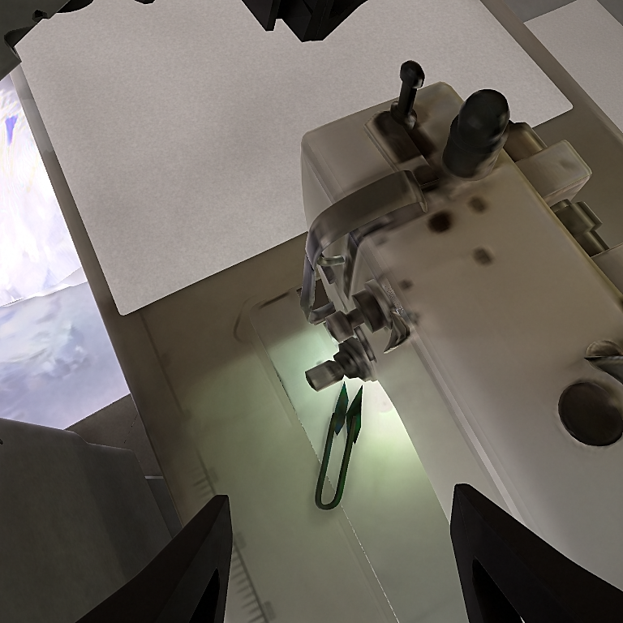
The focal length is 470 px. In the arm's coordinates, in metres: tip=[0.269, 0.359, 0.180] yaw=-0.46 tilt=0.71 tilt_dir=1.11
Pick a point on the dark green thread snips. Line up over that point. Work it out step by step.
Dark green thread snips: at (336, 421)
Spot straight below the gripper: (325, 488)
Error right in the image ≈ 0.009 m
Error up in the image ≈ 0.049 m
Image right, in the arm's axes = (cos(yaw), sin(yaw)) = (cos(-0.46), sin(-0.46)) = (0.896, -0.444)
Image up, in the arm's axes = (-sin(yaw), cos(yaw)) = (0.444, 0.896)
Move = error right · image right + error up · image up = 0.009 · (0.896, -0.444) + 0.049 · (0.444, 0.896) = (0.030, 0.040) m
New position = tip + move = (0.269, 0.359) + (0.030, 0.040) = (0.299, 0.399) m
Distance to move = √(0.030² + 0.040²) = 0.050 m
Lined up before moving (within 0.02 m)? 0.050 ≥ 0.02, so no
